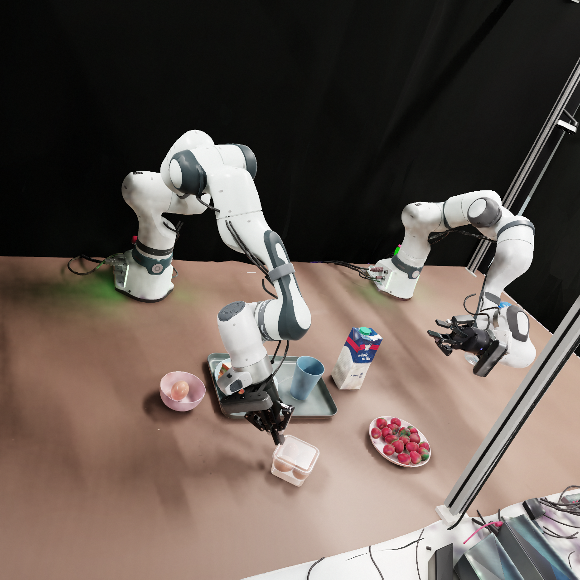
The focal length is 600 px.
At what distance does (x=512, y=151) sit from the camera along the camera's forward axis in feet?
8.46

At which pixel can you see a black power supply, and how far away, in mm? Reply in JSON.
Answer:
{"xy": [440, 568], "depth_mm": 1325}

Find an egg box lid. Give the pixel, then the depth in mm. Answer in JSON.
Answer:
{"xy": [298, 454], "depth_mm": 1449}

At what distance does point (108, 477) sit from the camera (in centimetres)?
130.5

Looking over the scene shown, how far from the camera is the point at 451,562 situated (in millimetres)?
1348

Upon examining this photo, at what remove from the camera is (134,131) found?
1829mm

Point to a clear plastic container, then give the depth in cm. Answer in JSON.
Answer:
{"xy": [290, 477], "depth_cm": 143.5}

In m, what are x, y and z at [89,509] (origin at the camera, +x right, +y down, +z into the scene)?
(-0.408, 0.446, 1.227)

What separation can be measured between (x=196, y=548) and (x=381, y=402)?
0.78m

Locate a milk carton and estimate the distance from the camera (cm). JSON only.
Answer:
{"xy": [359, 345], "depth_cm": 173.6}

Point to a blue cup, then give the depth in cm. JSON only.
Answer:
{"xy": [311, 367], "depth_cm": 172.3}

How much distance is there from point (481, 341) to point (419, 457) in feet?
1.20

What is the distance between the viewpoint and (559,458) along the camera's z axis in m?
1.88

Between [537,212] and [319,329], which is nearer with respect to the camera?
[319,329]

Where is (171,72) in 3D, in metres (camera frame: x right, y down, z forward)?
(-0.348, -0.637, 1.770)

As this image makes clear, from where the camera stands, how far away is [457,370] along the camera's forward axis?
2121 millimetres

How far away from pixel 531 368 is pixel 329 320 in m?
0.90

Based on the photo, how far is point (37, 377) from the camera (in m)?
1.48

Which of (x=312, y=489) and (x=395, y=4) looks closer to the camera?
(x=312, y=489)

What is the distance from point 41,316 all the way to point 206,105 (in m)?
0.81

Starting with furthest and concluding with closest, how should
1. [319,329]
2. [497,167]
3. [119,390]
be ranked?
1. [497,167]
2. [319,329]
3. [119,390]

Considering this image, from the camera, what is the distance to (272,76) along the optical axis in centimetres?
192.5
